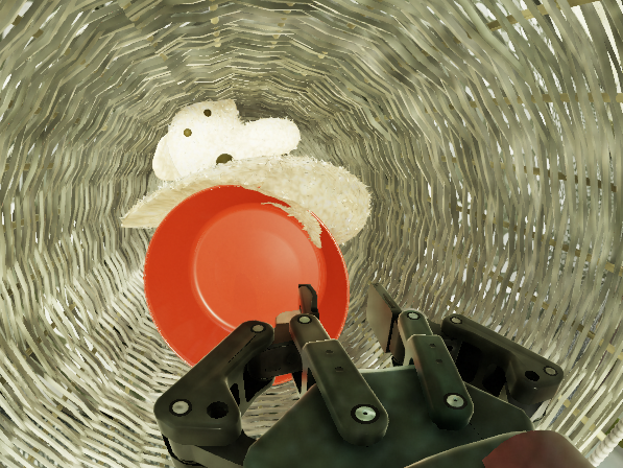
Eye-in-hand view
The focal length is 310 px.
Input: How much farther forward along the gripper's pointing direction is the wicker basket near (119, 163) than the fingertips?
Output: 3.8 centimetres
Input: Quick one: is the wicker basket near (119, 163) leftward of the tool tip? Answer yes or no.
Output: yes
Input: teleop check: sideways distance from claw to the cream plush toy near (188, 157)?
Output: 9.0 centimetres to the left
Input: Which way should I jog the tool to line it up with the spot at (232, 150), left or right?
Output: left
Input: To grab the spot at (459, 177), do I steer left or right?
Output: right
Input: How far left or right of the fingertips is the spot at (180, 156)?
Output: 9.5 centimetres to the left
